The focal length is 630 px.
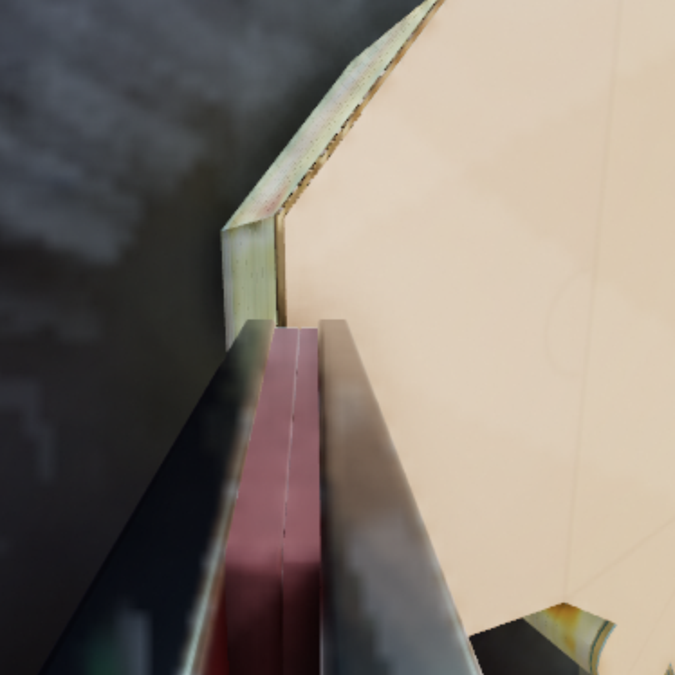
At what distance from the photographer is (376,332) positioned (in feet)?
0.297

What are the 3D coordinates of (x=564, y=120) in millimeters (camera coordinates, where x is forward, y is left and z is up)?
(101, -36, 35)

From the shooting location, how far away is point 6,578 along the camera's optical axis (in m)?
0.111

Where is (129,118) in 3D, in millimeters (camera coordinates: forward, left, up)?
(102, 35, 37)

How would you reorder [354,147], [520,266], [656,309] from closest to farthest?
[354,147]
[520,266]
[656,309]

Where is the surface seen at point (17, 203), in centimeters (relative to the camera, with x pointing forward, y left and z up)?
(9.6, 5.1, 2.1)

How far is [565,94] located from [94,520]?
11.1cm

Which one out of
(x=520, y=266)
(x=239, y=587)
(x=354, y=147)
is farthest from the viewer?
(x=520, y=266)

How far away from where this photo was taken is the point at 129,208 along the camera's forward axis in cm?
10.6

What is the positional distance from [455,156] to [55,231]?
6.5 cm

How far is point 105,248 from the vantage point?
0.105 metres

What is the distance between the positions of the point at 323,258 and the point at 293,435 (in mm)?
40

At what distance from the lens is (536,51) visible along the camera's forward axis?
0.094 metres

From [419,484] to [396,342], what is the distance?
0.083 ft

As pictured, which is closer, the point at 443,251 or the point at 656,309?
the point at 443,251

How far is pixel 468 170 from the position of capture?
92 millimetres

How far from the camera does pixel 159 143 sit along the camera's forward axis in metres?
0.105

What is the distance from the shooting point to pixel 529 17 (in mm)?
92

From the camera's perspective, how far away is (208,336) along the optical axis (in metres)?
0.120

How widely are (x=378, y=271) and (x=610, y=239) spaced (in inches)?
2.05

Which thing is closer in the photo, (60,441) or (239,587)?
(239,587)
